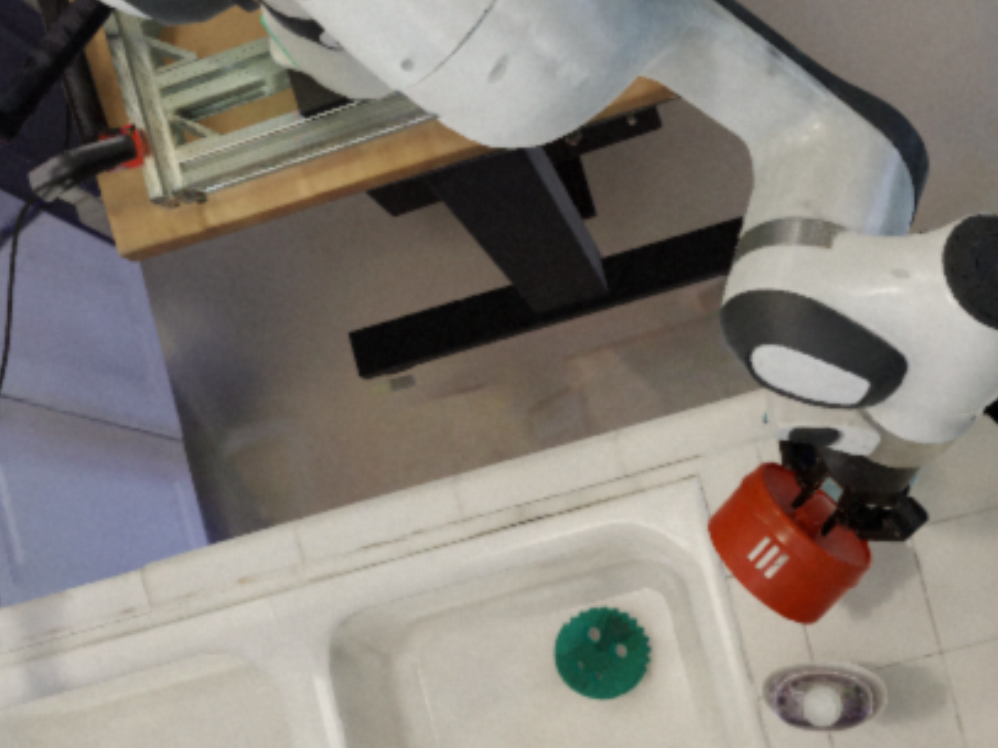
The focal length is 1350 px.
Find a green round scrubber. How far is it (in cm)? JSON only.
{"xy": [581, 680], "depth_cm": 139.4}
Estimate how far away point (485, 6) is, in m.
0.598
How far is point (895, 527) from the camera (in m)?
0.957
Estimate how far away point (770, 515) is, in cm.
101.9
